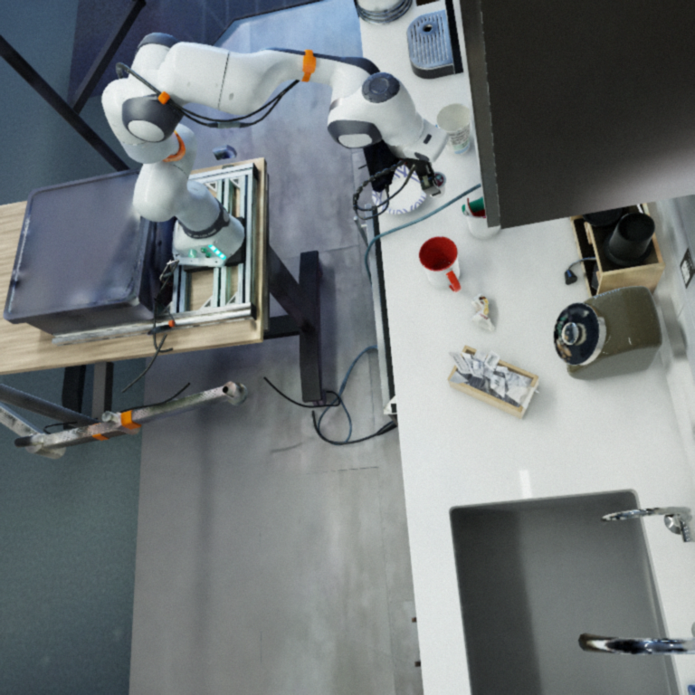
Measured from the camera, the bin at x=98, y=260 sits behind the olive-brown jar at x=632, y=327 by 0.57 meters.
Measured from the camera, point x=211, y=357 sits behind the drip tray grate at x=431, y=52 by 0.90 meters.
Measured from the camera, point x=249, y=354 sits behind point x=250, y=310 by 0.85 meters.
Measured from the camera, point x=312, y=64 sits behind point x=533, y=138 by 0.52 meters.
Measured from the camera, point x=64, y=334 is 1.97 meters away.
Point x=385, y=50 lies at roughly 1.92 meters from the camera.
